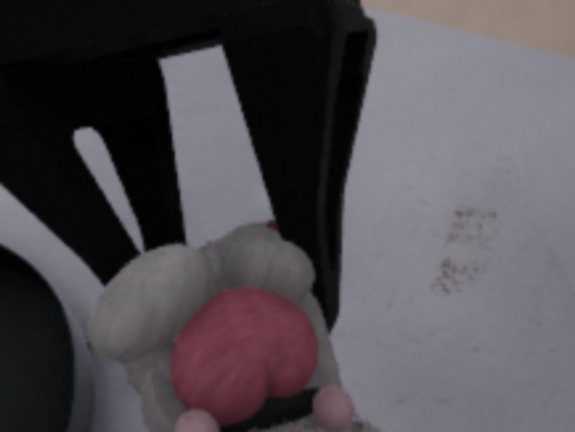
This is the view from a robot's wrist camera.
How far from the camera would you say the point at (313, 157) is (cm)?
12.2
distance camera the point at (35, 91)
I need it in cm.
13.0
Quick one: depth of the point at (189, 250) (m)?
0.128
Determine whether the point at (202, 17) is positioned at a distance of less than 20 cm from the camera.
yes
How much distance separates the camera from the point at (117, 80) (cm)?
16.1
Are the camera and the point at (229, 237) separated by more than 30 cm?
no
